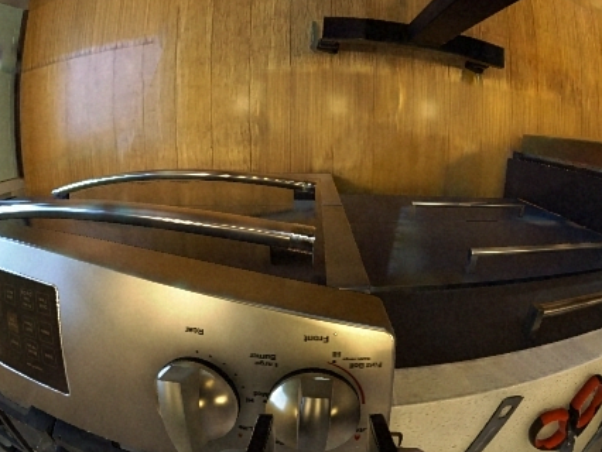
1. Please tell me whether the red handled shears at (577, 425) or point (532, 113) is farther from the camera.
point (532, 113)
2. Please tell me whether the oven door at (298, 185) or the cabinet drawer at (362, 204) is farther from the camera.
the cabinet drawer
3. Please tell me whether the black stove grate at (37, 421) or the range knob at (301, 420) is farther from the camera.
the black stove grate
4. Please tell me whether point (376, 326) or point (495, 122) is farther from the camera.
point (495, 122)
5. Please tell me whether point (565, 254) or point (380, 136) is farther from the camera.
point (380, 136)
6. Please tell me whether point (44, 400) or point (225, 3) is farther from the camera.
point (225, 3)
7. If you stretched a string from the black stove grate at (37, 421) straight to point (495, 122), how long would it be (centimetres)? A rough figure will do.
134 cm
